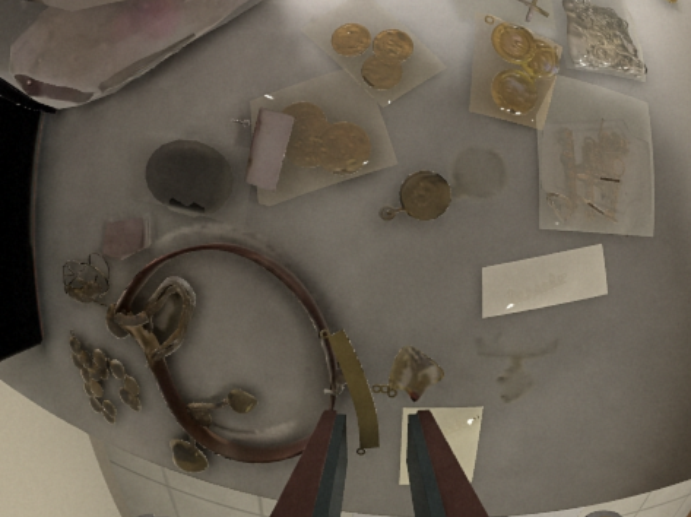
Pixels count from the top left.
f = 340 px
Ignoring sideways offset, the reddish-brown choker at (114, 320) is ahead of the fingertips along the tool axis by 4 centimeters.
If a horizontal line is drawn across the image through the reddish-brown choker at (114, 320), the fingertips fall below it.
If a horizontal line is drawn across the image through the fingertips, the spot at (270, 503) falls below it.
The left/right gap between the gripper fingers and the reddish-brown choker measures 13 centimeters to the left.
